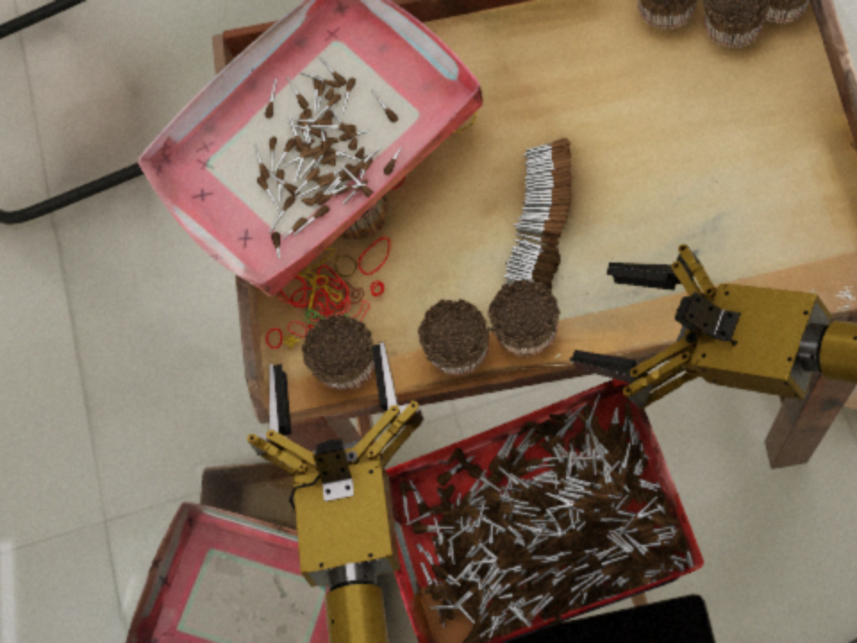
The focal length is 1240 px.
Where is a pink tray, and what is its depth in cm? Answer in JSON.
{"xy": [209, 152], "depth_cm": 137.1}
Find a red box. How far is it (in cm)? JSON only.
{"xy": [418, 474], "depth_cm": 148.9}
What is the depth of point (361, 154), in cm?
134.8
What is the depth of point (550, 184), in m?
1.365
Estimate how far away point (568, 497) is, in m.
1.442
